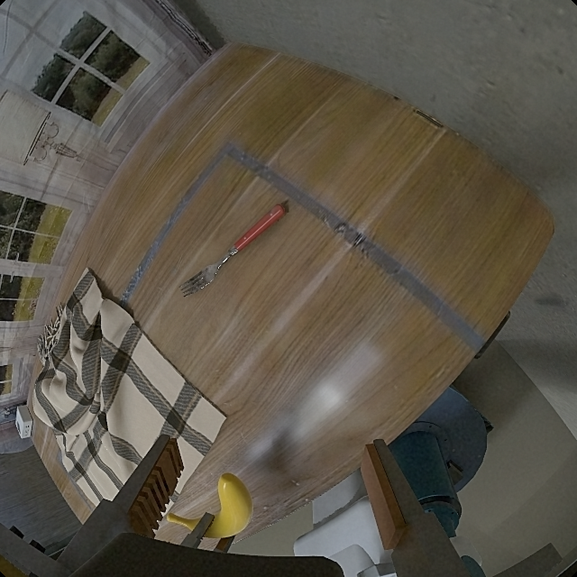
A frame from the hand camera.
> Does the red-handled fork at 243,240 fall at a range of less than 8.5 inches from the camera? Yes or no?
No.
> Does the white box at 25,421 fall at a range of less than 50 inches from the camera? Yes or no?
Yes.
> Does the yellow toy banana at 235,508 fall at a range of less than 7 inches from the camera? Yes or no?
No.
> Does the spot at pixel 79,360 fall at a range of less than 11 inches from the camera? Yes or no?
No.
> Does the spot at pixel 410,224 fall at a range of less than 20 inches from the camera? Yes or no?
Yes.
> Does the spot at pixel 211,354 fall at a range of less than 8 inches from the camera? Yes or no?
No.
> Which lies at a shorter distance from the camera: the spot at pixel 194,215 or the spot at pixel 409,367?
The spot at pixel 409,367.
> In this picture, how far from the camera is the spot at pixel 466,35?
6.2 inches.
